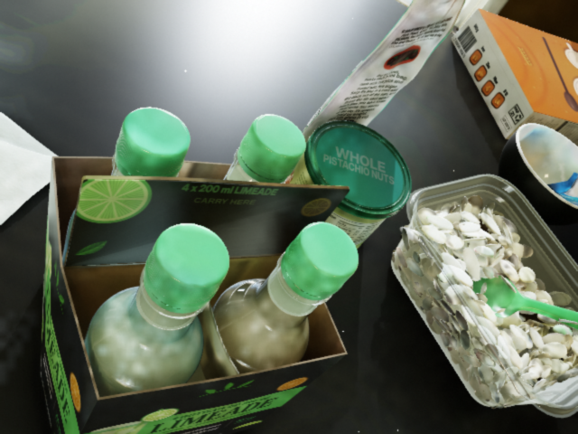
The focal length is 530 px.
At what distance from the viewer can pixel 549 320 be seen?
42.9 cm

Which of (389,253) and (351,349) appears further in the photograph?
(389,253)

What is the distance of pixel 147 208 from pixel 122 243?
0.023 metres

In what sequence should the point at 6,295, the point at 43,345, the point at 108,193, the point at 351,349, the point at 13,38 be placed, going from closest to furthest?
the point at 108,193, the point at 43,345, the point at 6,295, the point at 351,349, the point at 13,38

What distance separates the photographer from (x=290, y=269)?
201 millimetres

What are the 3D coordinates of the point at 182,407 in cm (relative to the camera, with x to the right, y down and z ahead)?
(-4.5, 8.1, 22.7)

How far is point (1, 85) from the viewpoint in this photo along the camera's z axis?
38.9 centimetres

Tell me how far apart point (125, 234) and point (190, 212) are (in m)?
0.026

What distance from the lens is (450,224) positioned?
0.428 metres

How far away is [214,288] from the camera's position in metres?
0.174

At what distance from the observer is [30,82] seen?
0.402 meters

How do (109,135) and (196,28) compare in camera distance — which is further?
(196,28)

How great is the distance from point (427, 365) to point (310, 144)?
18.9 cm

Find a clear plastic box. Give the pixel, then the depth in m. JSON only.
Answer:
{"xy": [432, 263], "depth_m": 0.396}

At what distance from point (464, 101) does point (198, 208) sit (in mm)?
551

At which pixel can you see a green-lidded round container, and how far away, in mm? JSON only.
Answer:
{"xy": [347, 154], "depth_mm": 401}

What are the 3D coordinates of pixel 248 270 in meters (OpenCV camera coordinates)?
(-0.020, 0.027, 0.266)

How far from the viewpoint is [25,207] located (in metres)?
0.342

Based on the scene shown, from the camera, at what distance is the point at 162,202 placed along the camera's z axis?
0.194 metres
